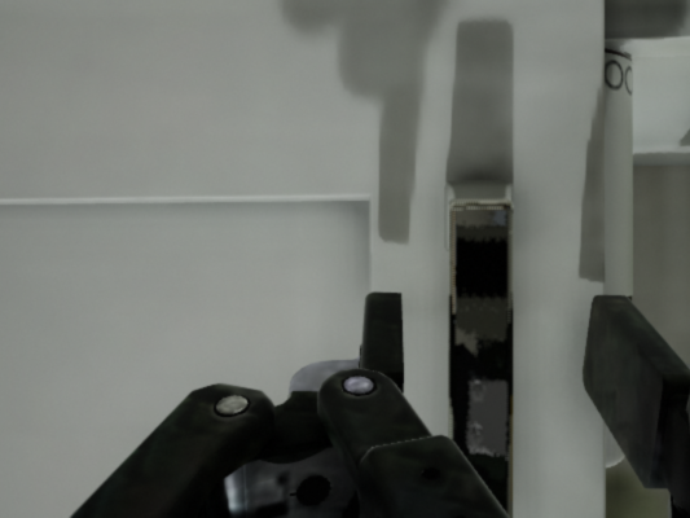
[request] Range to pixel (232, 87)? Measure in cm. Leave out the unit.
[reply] 20.0
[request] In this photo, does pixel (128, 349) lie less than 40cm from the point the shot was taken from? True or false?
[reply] true
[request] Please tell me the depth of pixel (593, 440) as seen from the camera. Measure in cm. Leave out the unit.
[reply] 18.6
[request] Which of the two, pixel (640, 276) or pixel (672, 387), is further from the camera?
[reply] pixel (640, 276)
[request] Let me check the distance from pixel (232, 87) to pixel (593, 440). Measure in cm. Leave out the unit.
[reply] 12.1
